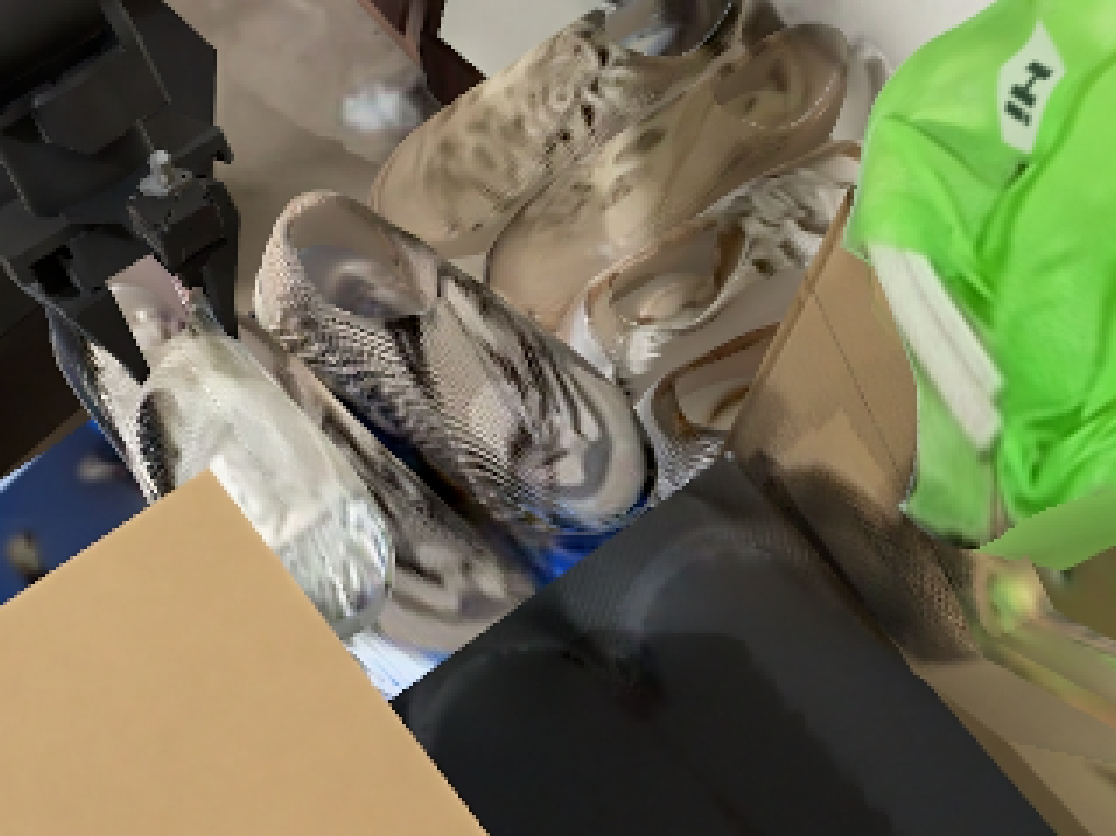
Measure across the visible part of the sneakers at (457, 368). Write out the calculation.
Real size ~ 8.8 cm
Edge pixels: (407, 436), (507, 303)
Apparent size = sqrt((507 - 407)**2 + (436 - 303)**2) = 166 px
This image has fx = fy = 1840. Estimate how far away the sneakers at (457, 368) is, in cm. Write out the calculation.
Depth = focal length * real size / apparent size = 1840 * 8.8 / 166 = 97.5 cm
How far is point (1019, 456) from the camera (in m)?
0.535
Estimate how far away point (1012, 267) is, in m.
0.529
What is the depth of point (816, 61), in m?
1.023
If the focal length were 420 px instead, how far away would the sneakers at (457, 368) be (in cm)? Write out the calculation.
Depth = focal length * real size / apparent size = 420 * 8.8 / 166 = 22.3 cm
